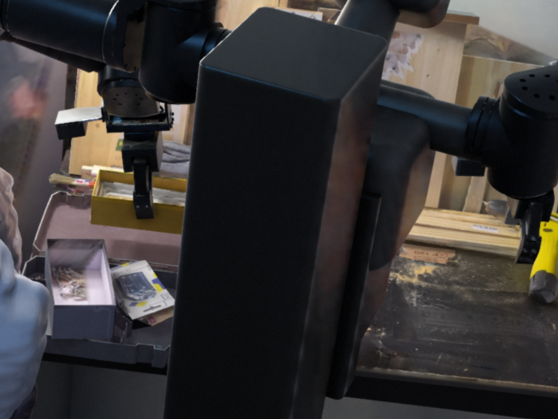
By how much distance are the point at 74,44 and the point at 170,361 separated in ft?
1.468

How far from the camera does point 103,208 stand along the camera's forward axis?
7.485ft

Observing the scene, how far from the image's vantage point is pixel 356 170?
5.242ft

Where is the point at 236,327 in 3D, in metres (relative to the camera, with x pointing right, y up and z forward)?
(-0.045, -0.127, 1.589)

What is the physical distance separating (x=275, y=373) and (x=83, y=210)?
3.007 ft

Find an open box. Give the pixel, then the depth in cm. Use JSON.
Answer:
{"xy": [90, 260], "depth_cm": 223.9}

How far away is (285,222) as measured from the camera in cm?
150.6

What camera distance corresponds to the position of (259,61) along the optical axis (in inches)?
58.30

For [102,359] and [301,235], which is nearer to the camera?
[301,235]

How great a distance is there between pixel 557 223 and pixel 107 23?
965mm

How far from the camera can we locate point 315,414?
1775 mm

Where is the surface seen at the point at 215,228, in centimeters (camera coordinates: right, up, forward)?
(-6.6, -1.9, 154.0)

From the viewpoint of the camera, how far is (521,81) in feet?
5.543

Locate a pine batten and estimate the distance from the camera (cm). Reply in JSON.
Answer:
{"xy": [447, 238], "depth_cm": 246.8}

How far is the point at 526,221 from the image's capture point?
2.183 m

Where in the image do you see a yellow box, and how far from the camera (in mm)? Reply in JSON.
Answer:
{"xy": [121, 217], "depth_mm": 2290}

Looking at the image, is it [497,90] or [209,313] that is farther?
[497,90]

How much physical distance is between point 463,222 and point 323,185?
1.070m

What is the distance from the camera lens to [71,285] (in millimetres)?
2205

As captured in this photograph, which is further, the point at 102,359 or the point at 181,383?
the point at 102,359
